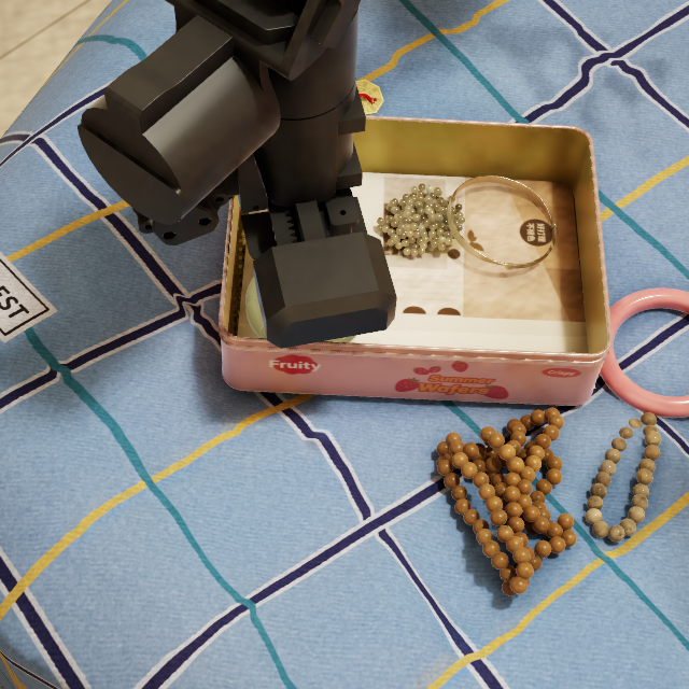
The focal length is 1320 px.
**Question:** For the pink tin box at (375, 375) and point (659, 69), which is farther from the camera?
**Answer:** point (659, 69)

**Question:** Using depth, how far is the pink bangle at (669, 301) from the bead bracelet at (634, 423)?
**Answer:** 3.1 inches

**Question:** Which is nearer in depth, the brown wooden bead string at (516, 489) or the thin metal bangle at (544, 256)?
**Answer:** the brown wooden bead string

**Question:** Give me the depth of the pink bangle at (669, 301).
**Answer:** 28.7 inches

**Question:** Kindly provide the distance between the pink tin box at (375, 375) and point (257, 606).
**Answer:** 5.3 inches

**Question:** What depth does the camera see the bead chain at (434, 211) at?
**Answer:** 29.6 inches

